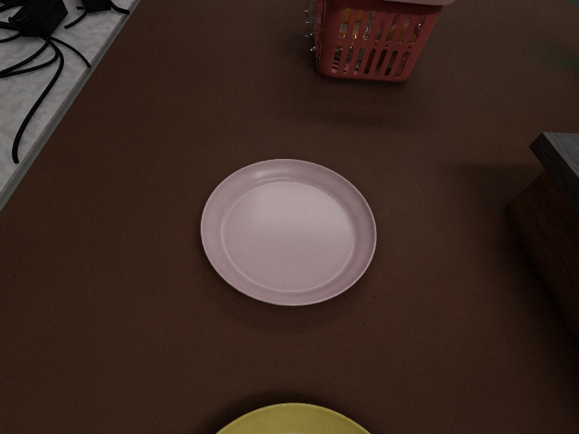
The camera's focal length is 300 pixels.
<question>is the pale pink plate @ (271, 211) thinner than 40 cm across
(Y/N)</question>
<answer>Y</answer>
<question>What's the 3D distance the pale pink plate @ (271, 211) to the small pink basket @ (414, 10)? [centimeters] Number only.</question>
<answer>36.7</answer>
<question>How far is the small pink basket from me, looking through this camera? [centimeters] Number only.</question>
<answer>44.0</answer>
<question>What's the camera depth reading for the pale pink plate @ (271, 211)? [centimeters] Number only.</question>
<answer>35.8</answer>
